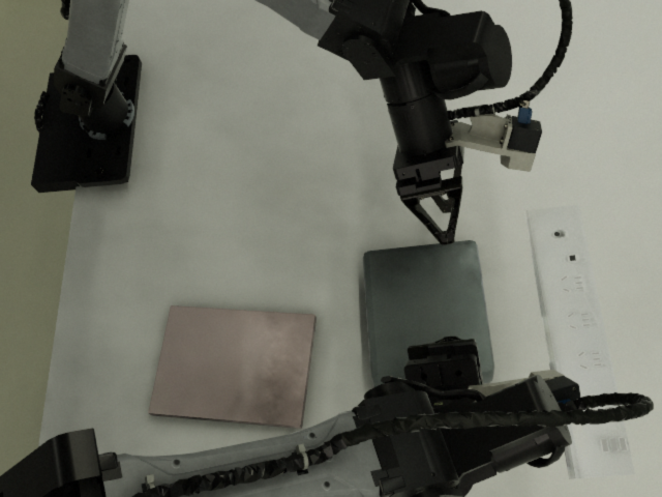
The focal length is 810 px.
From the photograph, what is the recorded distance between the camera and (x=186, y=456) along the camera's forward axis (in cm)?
49.5

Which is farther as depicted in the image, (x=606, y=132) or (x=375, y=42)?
(x=606, y=132)

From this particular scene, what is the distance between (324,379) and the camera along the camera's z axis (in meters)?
0.903

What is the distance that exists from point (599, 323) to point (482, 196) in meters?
0.203

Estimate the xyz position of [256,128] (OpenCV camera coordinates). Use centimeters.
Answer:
(-9.9, -15.7, 106.0)

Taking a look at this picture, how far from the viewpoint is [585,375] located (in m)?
0.863

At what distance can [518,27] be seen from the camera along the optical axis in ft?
3.505

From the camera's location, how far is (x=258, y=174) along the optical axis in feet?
3.380

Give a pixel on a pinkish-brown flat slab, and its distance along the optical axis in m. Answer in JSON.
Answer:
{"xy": [221, 352], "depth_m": 0.921}

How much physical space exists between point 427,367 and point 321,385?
0.218 metres

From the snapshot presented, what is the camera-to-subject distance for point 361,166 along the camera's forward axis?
1013 millimetres

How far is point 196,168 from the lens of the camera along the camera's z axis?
3.438 feet

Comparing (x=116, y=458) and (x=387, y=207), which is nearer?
(x=116, y=458)

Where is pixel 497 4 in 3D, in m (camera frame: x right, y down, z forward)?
(0.224, -0.329, 1.089)

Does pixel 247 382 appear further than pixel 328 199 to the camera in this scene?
No

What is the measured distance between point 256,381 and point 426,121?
344mm

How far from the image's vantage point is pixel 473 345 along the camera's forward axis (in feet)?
2.347

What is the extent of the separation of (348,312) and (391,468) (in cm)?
40.7
